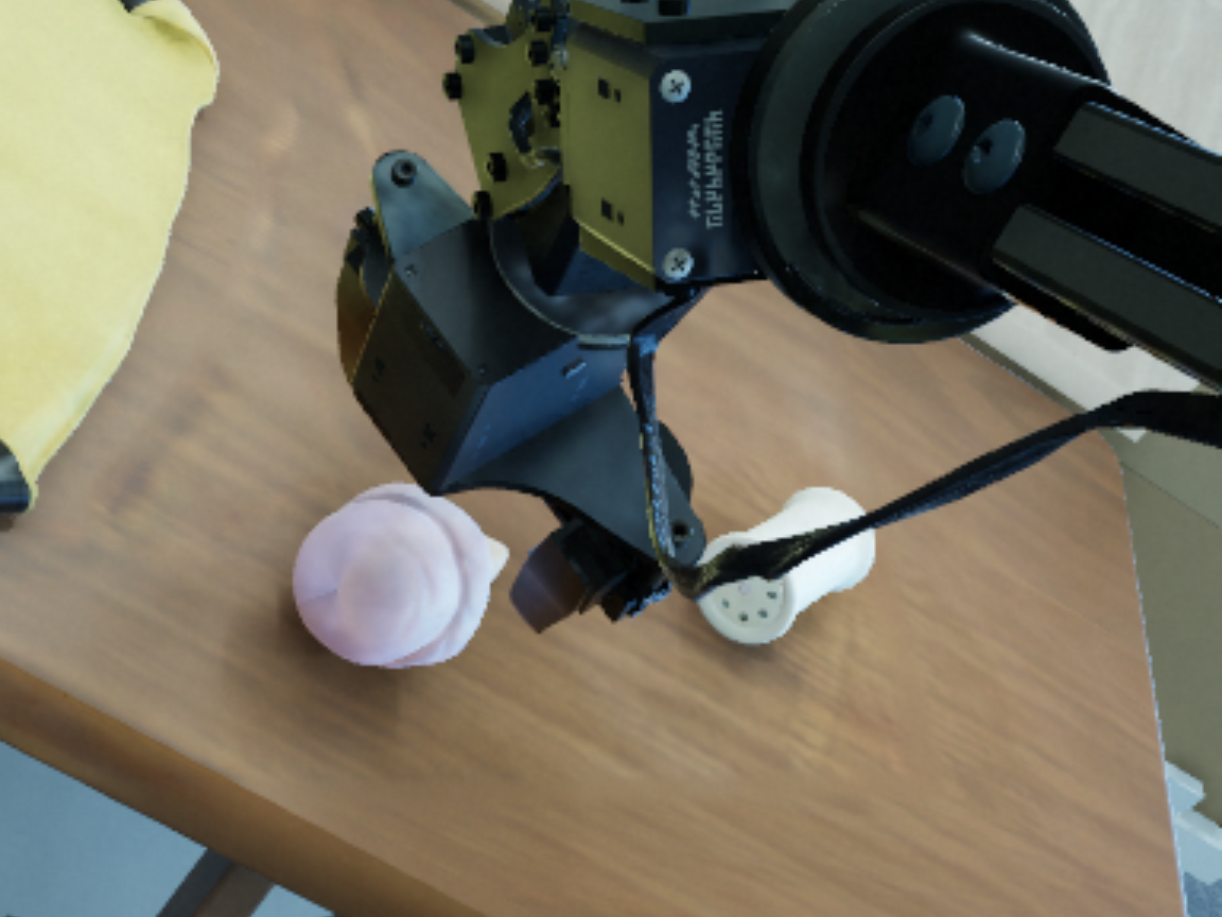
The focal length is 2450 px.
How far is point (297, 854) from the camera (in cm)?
52.2
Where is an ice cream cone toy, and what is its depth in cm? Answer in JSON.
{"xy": [418, 558], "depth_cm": 53.3}
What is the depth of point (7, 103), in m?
0.608
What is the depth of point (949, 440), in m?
0.790
